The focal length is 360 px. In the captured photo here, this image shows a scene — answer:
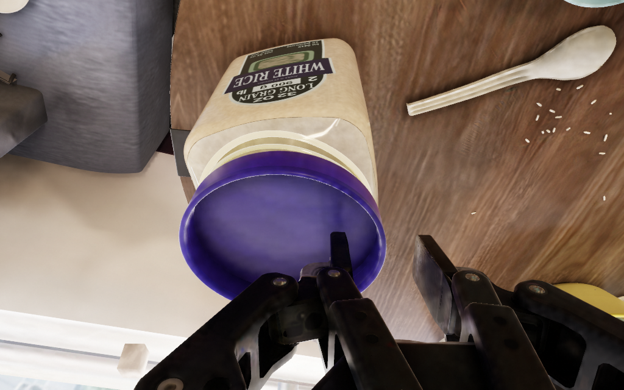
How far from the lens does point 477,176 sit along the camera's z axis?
0.337 m

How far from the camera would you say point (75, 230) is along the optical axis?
3.430 feet

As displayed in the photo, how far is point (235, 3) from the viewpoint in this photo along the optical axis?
0.821ft

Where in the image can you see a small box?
(129, 359)

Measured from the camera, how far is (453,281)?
12.2 centimetres

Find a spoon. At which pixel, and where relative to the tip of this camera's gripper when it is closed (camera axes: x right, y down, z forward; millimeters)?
(579, 53), offset (157, -127, 85)

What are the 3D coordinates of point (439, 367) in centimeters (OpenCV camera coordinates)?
(3.0, 4.1, 8.5)

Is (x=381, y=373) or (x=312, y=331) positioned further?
(x=312, y=331)

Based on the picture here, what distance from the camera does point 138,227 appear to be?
1.113 metres

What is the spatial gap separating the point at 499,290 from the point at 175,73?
0.872 ft

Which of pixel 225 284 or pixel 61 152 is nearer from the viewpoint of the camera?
pixel 225 284

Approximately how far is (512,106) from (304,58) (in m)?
0.181

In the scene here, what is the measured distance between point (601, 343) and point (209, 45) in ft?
0.904

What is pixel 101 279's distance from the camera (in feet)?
3.122

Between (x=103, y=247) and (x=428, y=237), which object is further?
(x=103, y=247)

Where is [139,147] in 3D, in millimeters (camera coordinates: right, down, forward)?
(-535, -148, 1116)

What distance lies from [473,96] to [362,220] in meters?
0.176

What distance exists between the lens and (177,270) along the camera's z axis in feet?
3.384

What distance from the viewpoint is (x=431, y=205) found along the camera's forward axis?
36.0cm
